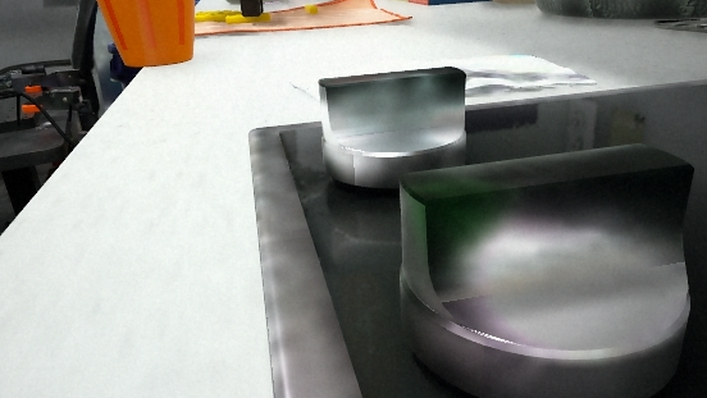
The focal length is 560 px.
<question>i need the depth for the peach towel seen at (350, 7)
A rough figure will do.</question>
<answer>0.84 metres</answer>
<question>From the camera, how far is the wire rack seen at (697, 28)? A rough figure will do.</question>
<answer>0.40 metres</answer>
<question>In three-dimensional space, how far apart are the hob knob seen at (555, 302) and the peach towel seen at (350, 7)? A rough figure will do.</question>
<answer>0.82 metres</answer>
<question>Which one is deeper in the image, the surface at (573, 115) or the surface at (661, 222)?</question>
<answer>the surface at (573, 115)</answer>
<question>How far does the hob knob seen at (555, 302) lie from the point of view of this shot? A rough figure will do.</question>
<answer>0.07 metres</answer>
